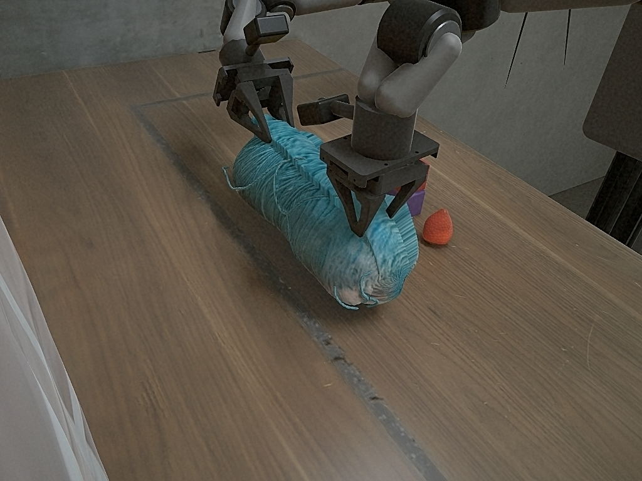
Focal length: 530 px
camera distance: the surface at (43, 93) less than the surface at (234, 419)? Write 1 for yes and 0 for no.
0

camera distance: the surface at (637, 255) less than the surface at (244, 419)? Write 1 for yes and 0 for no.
0

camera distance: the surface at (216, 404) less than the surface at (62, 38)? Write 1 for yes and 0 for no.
1

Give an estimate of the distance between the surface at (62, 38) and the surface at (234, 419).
approximately 0.930 m

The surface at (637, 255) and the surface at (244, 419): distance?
approximately 0.581 m

